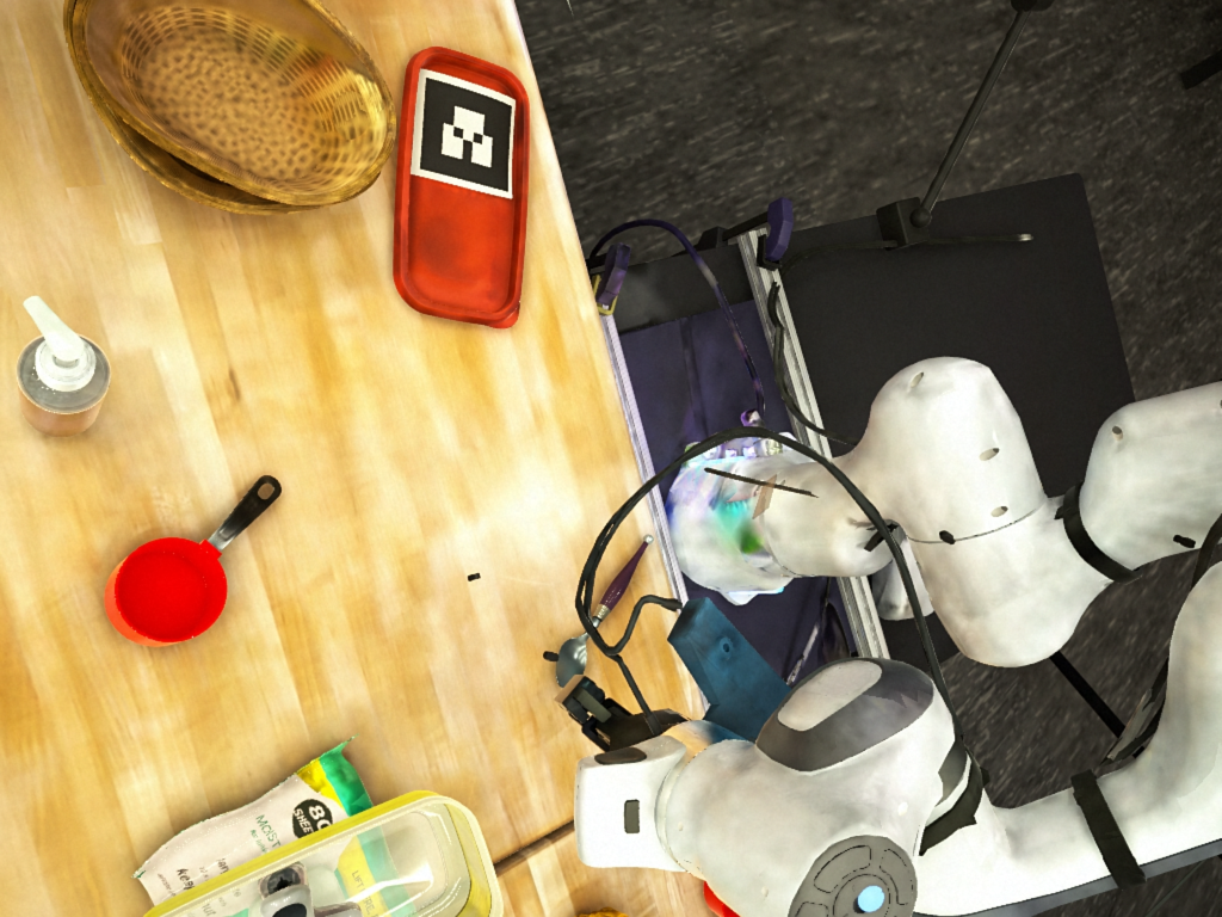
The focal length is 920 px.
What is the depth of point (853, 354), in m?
1.207
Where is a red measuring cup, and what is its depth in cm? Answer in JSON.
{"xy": [166, 601], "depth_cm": 65.8}
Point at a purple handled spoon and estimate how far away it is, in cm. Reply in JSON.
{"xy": [611, 592], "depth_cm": 84.9}
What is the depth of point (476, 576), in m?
0.710
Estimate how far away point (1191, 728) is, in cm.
49.1
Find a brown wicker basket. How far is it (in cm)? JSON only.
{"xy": [276, 109], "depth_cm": 71.8}
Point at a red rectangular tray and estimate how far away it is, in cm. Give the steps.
Pixel: (456, 223)
Edge pixels: (454, 319), (469, 55)
Apparent size = sqrt((469 - 454)**2 + (319 - 55)**2) = 264 px
Real size ~ 24.4 cm
Depth = focal length * real size / apparent size = 920 * 24.4 / 264 = 85.0 cm
